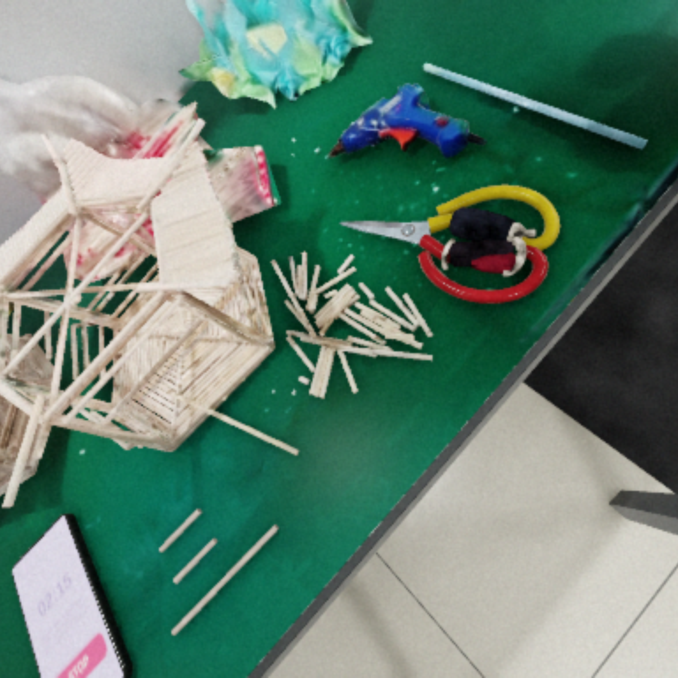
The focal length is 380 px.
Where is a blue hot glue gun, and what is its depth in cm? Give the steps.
Position in the image: (392, 120)
Edge pixels: (406, 83), (406, 150)
Size in the image = 150 − 83 = 67 px
Physical size ≈ 7.1 cm
Distance from the camera = focal length × physical size ÷ size in the image = 380 × 7.1 ÷ 67 = 40.3 cm
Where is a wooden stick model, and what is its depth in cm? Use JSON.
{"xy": [203, 369], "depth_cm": 38.0}
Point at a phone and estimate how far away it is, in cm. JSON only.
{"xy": [83, 645], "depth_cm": 31.9}
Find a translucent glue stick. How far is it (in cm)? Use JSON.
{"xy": [613, 133], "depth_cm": 32.6}
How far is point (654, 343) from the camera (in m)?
0.936
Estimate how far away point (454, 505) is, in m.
0.958
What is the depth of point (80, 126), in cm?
46.4
